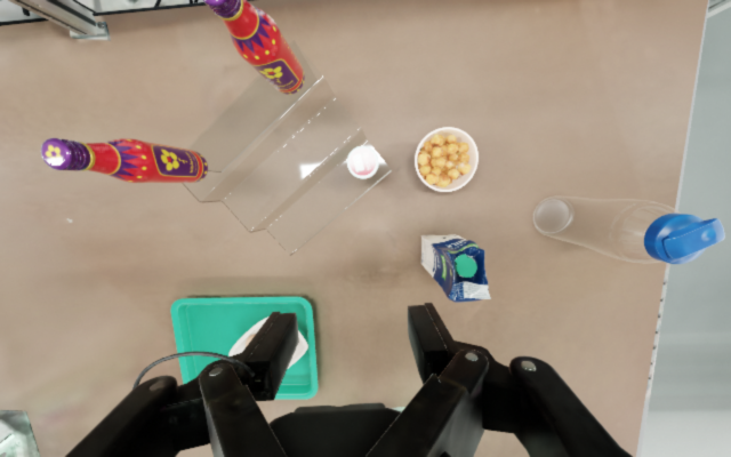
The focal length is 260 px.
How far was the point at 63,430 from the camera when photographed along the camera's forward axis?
0.709 m

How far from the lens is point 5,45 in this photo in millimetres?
540

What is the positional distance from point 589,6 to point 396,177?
18.61 inches

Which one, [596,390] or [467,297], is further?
[596,390]

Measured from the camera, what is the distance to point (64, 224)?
1.993ft

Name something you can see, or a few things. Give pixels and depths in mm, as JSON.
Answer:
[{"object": "clear bottle", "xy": [604, 233], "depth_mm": 377}, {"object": "clear display stand", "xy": [273, 186], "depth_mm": 480}, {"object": "milk carton", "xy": [464, 282], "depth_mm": 396}]

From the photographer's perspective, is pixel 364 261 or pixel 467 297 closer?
pixel 467 297

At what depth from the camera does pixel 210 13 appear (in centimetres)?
50.9

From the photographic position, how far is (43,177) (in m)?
0.590

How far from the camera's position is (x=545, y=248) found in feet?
1.868

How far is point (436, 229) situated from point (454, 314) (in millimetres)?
207

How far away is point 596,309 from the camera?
58.8 cm

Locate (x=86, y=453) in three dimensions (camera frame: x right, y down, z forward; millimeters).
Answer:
(-76, 61, 71)

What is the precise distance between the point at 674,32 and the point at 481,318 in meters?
0.666

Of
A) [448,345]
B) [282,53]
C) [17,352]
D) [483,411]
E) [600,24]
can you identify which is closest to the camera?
[483,411]

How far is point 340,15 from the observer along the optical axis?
0.504 meters

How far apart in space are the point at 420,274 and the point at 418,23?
51.0cm

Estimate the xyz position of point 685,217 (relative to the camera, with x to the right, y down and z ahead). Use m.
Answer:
(0.385, -0.013, 0.313)
